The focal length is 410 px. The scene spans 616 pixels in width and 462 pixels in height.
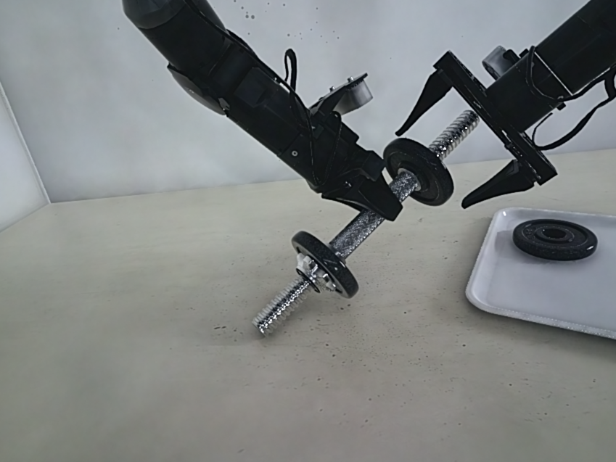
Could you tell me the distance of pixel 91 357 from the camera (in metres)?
0.433

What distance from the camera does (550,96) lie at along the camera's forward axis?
0.369 metres

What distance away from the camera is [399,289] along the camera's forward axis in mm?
477

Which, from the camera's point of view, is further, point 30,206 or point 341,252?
point 30,206

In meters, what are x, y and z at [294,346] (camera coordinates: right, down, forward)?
(-0.013, 0.117, 0.411)

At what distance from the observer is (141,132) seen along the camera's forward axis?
85.2 cm

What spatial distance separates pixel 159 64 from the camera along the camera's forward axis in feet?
2.596

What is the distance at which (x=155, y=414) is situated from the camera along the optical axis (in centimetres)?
35.4

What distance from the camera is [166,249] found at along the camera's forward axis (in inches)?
25.47

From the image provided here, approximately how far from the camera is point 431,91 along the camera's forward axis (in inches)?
16.02

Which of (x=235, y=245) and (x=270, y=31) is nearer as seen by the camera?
(x=235, y=245)

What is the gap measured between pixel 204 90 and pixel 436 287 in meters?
0.327

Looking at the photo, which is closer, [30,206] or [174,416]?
[174,416]

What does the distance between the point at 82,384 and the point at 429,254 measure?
42.7cm

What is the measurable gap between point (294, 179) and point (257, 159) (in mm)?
89

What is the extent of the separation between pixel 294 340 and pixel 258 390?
69mm

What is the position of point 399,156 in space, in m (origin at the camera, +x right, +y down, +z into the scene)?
(0.105, -0.086, 0.466)
